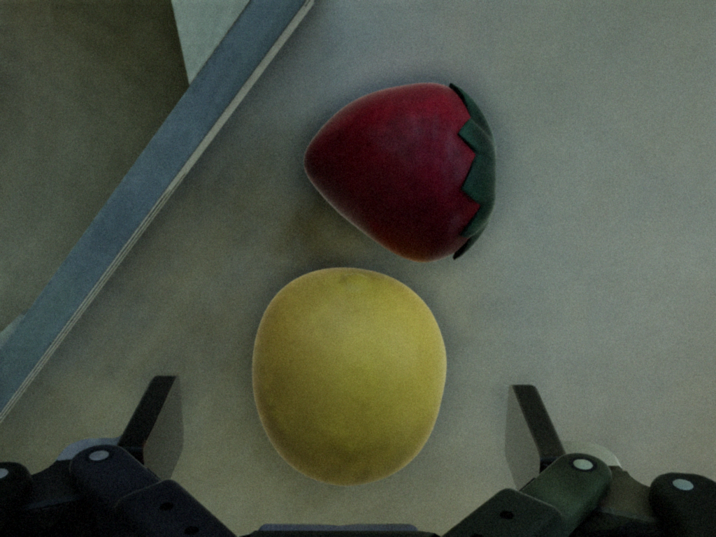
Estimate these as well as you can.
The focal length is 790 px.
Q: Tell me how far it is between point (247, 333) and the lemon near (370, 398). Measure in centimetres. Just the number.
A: 6.7
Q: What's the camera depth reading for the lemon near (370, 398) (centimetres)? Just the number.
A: 19.4
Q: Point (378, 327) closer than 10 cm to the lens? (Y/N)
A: N.
